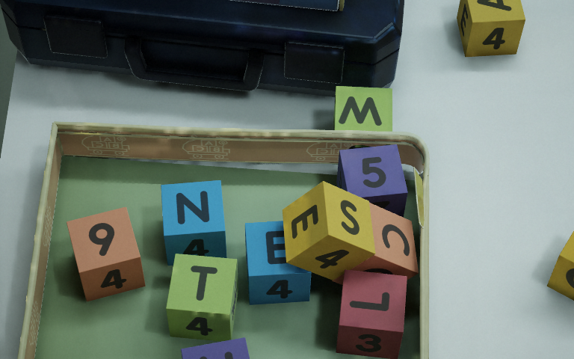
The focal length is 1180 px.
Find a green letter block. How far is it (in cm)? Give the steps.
Location: (374, 114)
Endpoints: (334, 107), (392, 109)
Size in the image = sqrt((392 - 334)^2 + (109 - 107)^2) = 58 px
Physical size: about 5.0 cm
Distance from the camera = focal length * physical size / size in the image = 1180 * 5.0 / 58 = 101.7 cm
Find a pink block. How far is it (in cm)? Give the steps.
Location: (375, 320)
Endpoints: (367, 356), (376, 273)
Size in the image = sqrt((376 - 367)^2 + (356 - 273)^2) = 83 px
Physical size: about 6.8 cm
Distance from the camera = focal length * physical size / size in the image = 1180 * 6.8 / 83 = 96.7 cm
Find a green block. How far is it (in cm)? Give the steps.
Location: (191, 297)
Endpoints: (198, 339), (206, 256)
Size in the image = sqrt((206 - 198)^2 + (339 - 256)^2) = 83 px
Physical size: about 6.8 cm
Distance from the camera = focal length * physical size / size in the image = 1180 * 6.8 / 83 = 96.7 cm
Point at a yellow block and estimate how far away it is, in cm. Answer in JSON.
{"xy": [331, 235], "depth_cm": 88.6}
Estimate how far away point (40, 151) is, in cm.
104.8
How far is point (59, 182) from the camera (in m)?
1.027
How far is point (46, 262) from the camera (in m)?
0.978
